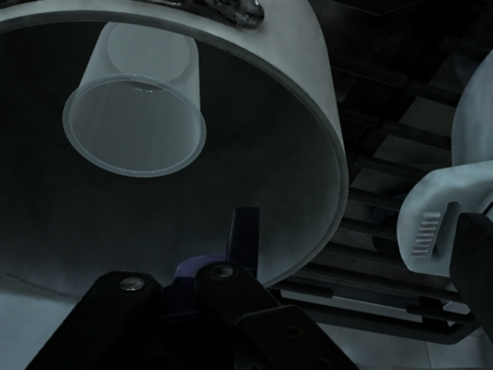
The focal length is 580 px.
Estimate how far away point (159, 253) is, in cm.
36.1
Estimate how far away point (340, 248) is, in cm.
49.1
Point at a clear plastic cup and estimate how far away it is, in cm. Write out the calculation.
Position in the image: (125, 72)
Endpoints: (74, 90), (200, 111)
Span in the image = √((200 − 74)² + (111 − 90)²) = 128 px
Real span ≈ 5.9 cm
Depth = focal length × real span / span in the image = 580 × 5.9 / 128 = 26.7 cm
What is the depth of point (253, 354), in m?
0.10
